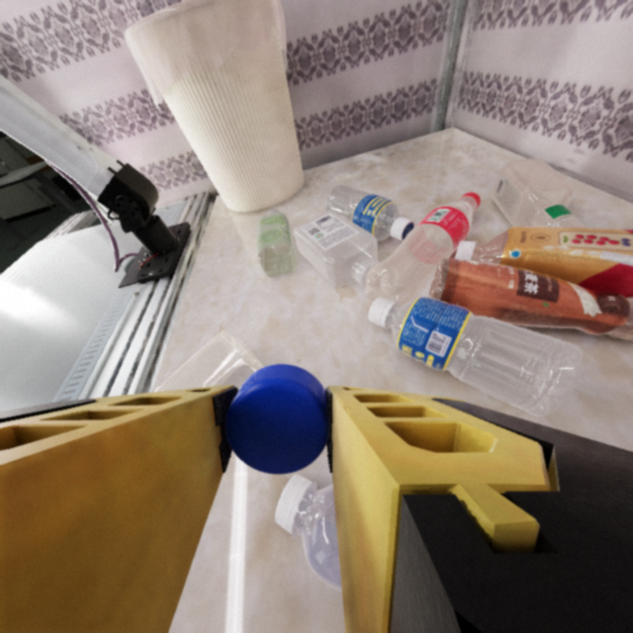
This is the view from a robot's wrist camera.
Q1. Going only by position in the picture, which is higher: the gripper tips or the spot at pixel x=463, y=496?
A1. the gripper tips

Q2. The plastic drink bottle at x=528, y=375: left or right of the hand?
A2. right

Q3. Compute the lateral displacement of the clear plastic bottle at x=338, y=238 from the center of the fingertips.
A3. right 4 cm

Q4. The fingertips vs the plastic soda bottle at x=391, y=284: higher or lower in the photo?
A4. lower

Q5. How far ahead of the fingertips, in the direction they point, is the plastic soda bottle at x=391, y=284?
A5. ~18 cm

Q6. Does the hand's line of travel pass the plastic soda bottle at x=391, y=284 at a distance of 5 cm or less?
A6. no

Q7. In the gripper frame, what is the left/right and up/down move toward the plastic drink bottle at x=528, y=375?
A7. right 16 cm and down 3 cm

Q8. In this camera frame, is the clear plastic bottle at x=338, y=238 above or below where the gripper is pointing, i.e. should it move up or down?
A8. up

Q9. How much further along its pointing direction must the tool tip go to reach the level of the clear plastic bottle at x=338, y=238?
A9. ~27 cm

